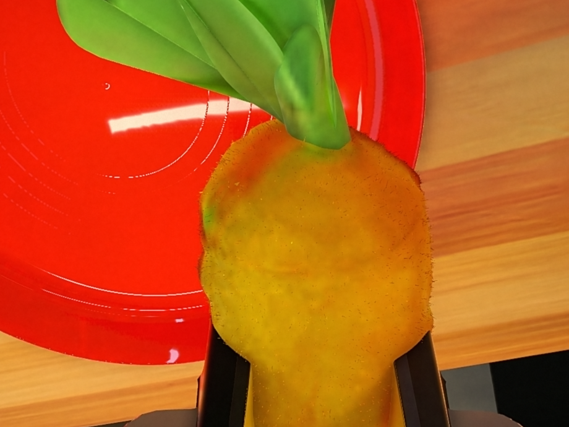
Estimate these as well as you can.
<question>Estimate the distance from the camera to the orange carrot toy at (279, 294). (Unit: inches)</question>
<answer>Approximately 3.9 inches.</answer>
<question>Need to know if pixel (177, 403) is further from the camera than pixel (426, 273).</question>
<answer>Yes.</answer>
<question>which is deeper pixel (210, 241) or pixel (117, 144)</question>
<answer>Pixel (117, 144).</answer>
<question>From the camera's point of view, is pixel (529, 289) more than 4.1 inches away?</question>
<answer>Yes.</answer>
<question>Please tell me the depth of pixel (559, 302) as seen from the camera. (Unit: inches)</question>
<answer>Approximately 8.8 inches.</answer>
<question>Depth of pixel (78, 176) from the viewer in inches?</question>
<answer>Approximately 8.6 inches.</answer>
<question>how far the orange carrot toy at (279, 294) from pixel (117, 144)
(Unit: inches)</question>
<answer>Approximately 5.0 inches.</answer>
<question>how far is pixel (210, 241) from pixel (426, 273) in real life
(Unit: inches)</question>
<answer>Approximately 1.3 inches.</answer>
